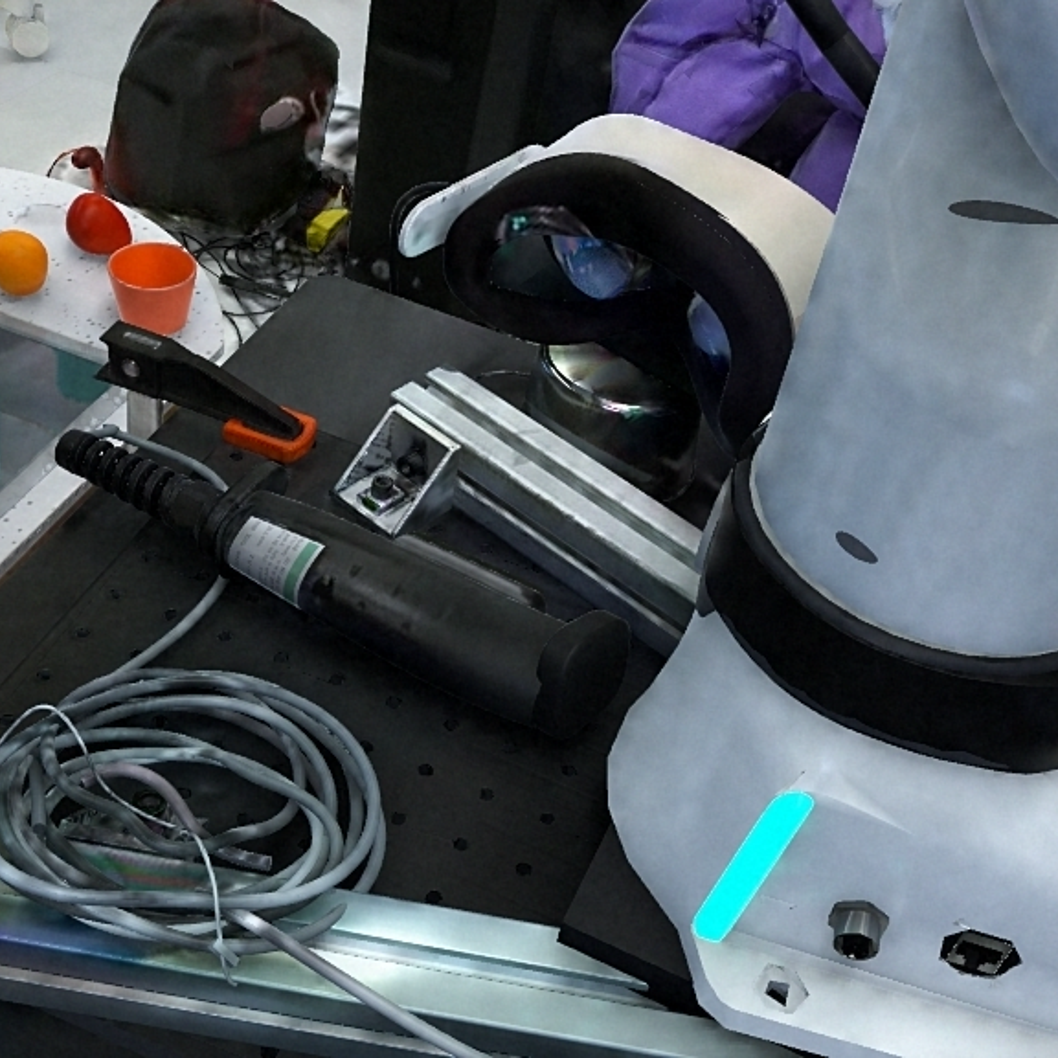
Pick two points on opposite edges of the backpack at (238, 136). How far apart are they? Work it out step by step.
Physical span ~ 28.2 cm
Edges: (125, 65), (310, 182)
Span in pixels = sqrt((310 - 125)**2 + (182 - 65)**2) = 219 px
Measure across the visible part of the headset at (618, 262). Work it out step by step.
Physical span ~ 11.0 cm
Edges: (573, 345), (689, 134)
Span in pixels = sqrt((689 - 573)**2 + (345 - 134)**2) = 241 px
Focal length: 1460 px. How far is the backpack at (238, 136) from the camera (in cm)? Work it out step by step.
Distance from the camera = focal length * physical span / span in pixels = 1460 * 28.2 / 219 = 188.0 cm
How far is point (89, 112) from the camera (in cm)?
230.8
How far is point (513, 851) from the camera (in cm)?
53.9
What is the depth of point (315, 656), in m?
0.594
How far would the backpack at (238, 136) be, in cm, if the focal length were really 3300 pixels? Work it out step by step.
Distance from the camera = focal length * physical span / span in pixels = 3300 * 28.2 / 219 = 424.9 cm
